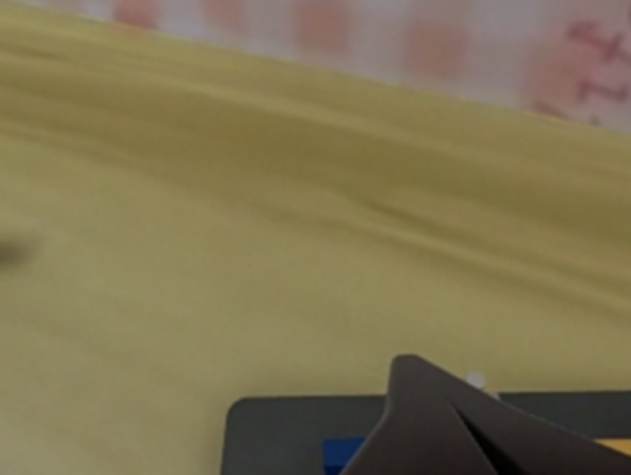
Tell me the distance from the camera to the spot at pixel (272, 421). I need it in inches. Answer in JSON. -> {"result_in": 4.7}
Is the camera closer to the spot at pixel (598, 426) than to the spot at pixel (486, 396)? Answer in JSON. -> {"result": false}
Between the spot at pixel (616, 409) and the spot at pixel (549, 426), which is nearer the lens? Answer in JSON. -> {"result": "spot at pixel (549, 426)"}
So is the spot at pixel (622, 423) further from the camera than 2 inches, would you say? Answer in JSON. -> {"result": true}
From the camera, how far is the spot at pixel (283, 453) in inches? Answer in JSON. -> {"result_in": 4.5}
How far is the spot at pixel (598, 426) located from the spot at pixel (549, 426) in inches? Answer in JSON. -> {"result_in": 2.9}
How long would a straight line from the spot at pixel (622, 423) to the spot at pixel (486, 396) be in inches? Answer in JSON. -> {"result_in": 2.7}
